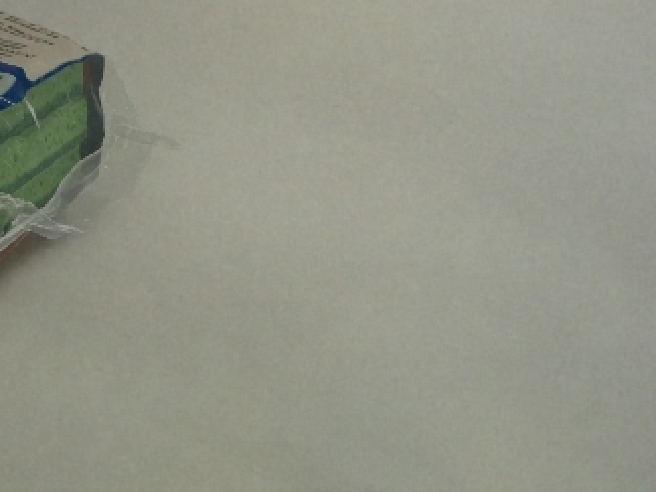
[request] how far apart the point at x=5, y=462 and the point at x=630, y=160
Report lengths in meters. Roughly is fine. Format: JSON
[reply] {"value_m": 0.3}
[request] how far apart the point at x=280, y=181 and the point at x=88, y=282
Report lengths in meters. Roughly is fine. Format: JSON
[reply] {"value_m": 0.1}
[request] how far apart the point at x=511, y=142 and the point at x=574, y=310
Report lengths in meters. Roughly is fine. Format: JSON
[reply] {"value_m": 0.1}
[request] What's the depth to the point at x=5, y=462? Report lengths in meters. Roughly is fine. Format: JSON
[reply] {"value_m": 1.2}
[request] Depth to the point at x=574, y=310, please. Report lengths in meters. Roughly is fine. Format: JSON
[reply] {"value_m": 1.3}
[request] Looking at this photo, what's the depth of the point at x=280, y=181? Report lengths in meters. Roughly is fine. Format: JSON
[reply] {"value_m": 1.4}
